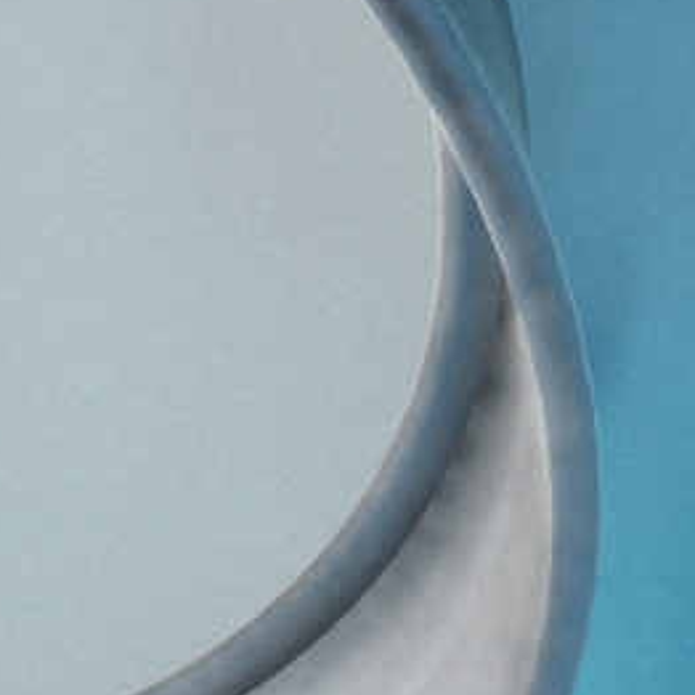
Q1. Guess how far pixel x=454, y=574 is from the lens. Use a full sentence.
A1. The estimated depth of pixel x=454, y=574 from the camera is 135 millimeters.

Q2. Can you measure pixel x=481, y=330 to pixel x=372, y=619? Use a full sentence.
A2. Taking depth into account, pixel x=481, y=330 and pixel x=372, y=619 are 31 millimeters apart.

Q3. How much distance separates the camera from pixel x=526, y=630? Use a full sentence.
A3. From the lens, pixel x=526, y=630 is about 111 millimeters away.

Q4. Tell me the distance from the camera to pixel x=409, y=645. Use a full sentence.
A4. The camera sees pixel x=409, y=645 at a depth of 140 millimeters.

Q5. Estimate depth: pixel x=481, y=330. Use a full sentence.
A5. From the lens, pixel x=481, y=330 is about 134 millimeters away.

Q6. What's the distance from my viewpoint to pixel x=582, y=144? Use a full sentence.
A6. Seen from the camera, pixel x=582, y=144 lies at a depth of 127 millimeters.

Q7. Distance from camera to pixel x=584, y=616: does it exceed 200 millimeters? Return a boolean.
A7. False

